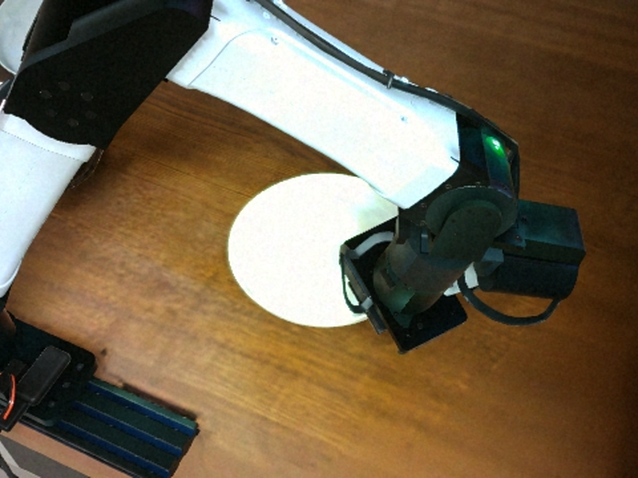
Question: Tell me the distance from the viewpoint to the spot at pixel 161,124. Answer in a sentence.
Answer: The spot at pixel 161,124 sits 98.6 centimeters from the camera.

Question: So how far away from us is the spot at pixel 597,225 in this picture? Answer in a sentence.
Answer: The spot at pixel 597,225 sits 87.7 centimeters from the camera.

Question: dist the spot at pixel 72,311 to the spot at pixel 481,53? Answer in a sentence.
Answer: The spot at pixel 72,311 and the spot at pixel 481,53 are 55.1 centimeters apart.

Question: Please estimate how far the spot at pixel 311,120 lies from the spot at pixel 161,124. Answer in a sentence.
Answer: The distance from the spot at pixel 311,120 to the spot at pixel 161,124 is 51.0 centimeters.

Question: what depth is the spot at pixel 72,311 at
Answer in a sentence.
Answer: The scene depth at the spot at pixel 72,311 is 83.4 centimeters.

Question: depth from camera for the spot at pixel 614,65
Answer in a sentence.
Answer: The distance from the camera to the spot at pixel 614,65 is 101.9 centimeters.

